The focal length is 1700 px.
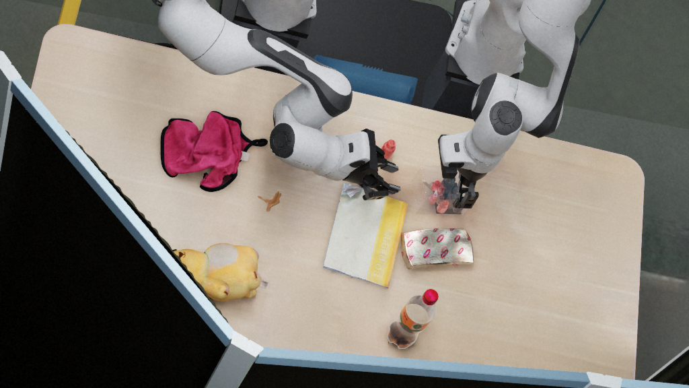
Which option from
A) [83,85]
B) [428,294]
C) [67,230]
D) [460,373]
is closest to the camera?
[460,373]

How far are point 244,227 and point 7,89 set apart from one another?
126.4 centimetres

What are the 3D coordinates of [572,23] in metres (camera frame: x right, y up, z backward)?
(0.448, 0.333, -3.339)

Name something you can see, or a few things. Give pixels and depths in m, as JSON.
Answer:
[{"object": "clear bottle", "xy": [404, 333], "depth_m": 3.517}, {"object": "pink cloth", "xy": [176, 141], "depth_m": 3.646}]

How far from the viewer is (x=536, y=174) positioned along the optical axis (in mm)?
3856

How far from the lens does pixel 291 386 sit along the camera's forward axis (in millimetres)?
2471

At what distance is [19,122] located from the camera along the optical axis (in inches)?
97.88

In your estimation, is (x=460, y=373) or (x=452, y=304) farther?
(x=452, y=304)

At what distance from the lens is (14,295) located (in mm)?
3003

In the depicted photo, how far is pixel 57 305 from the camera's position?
287.0 centimetres

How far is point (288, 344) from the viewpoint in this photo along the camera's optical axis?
139.09 inches

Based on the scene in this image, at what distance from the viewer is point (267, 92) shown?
377.1cm

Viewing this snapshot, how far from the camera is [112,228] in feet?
8.142

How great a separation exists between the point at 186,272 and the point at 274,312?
1.201 m

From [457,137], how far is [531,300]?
426 millimetres

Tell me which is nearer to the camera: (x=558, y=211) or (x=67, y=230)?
(x=67, y=230)

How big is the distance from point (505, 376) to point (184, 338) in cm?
47.8

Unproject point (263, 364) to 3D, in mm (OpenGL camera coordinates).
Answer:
(-113, -237, -2379)
